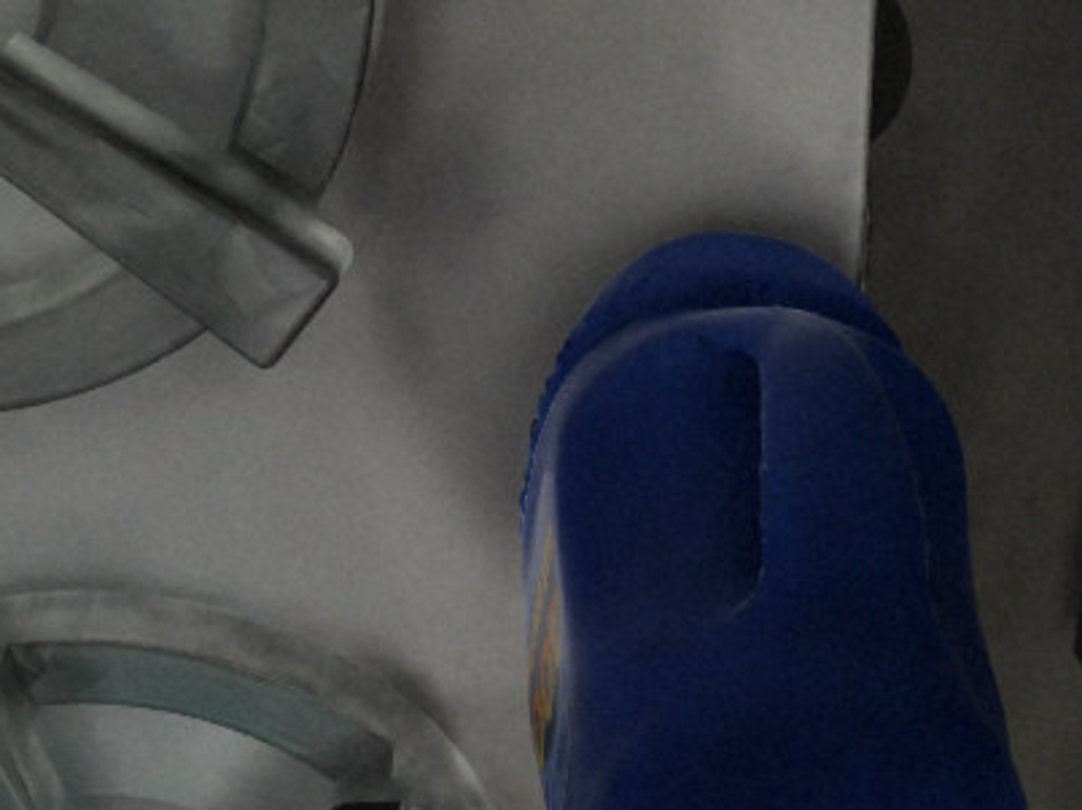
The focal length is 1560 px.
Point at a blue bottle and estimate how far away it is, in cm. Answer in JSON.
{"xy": [833, 668], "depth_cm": 13.9}
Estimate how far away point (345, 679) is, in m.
0.248
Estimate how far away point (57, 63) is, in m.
0.179
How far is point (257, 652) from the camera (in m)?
0.242
